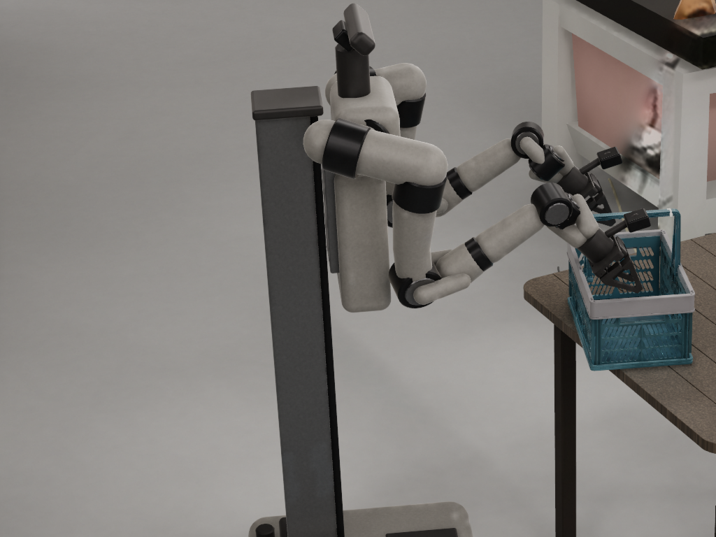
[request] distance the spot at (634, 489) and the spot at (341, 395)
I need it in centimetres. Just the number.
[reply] 86
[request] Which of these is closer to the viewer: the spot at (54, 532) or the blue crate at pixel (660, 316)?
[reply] blue crate at pixel (660, 316)
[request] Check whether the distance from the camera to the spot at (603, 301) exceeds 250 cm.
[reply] Yes
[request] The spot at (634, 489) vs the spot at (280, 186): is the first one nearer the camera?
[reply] No
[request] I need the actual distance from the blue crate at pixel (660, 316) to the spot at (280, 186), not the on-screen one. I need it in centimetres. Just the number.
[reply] 86
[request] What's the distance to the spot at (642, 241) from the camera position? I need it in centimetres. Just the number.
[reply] 396
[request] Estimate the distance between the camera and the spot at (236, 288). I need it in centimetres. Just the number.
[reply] 566
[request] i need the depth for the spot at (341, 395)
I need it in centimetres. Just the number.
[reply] 507
